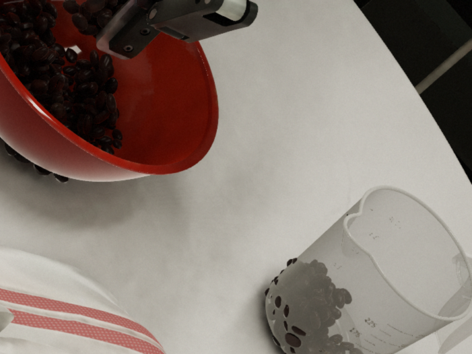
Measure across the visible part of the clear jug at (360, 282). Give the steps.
Physical span ≈ 7.5 cm
Edge pixels: (318, 238), (416, 341)
Span in the image = √((416 − 318)² + (341 − 238)²) = 142 px
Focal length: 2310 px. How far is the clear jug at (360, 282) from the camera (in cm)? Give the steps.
Depth = focal length × physical span ÷ span in the image = 2310 × 7.5 ÷ 142 = 122.0 cm
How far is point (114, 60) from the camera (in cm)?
124.4
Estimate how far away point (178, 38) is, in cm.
110.7
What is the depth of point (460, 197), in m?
1.441
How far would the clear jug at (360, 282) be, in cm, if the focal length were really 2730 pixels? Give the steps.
Depth = focal length × physical span ÷ span in the image = 2730 × 7.5 ÷ 142 = 144.2 cm
